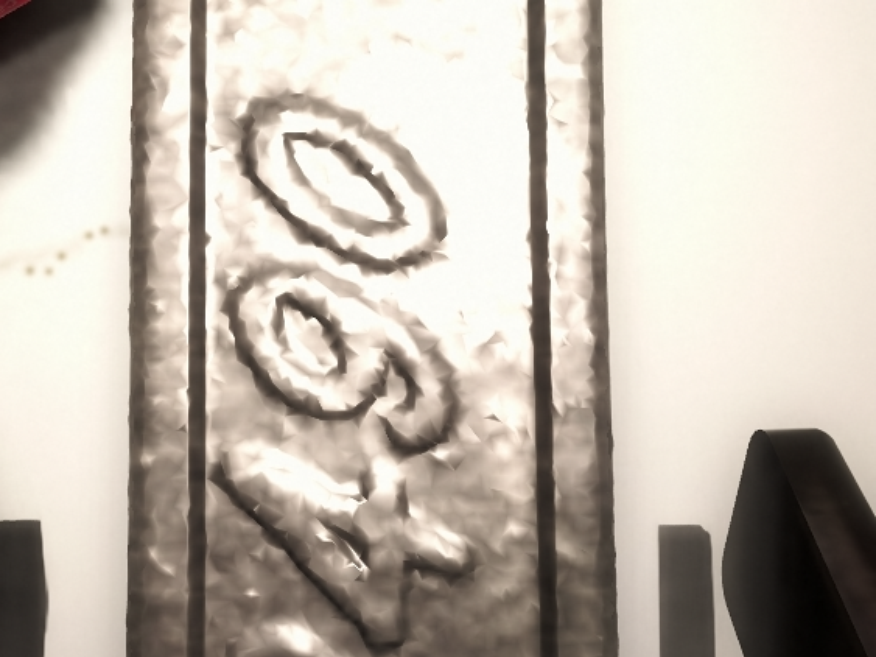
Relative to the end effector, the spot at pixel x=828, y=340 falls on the right.
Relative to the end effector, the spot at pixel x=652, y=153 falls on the right.
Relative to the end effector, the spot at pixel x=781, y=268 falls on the right.
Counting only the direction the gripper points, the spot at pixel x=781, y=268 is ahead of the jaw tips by 3.2 centimetres.
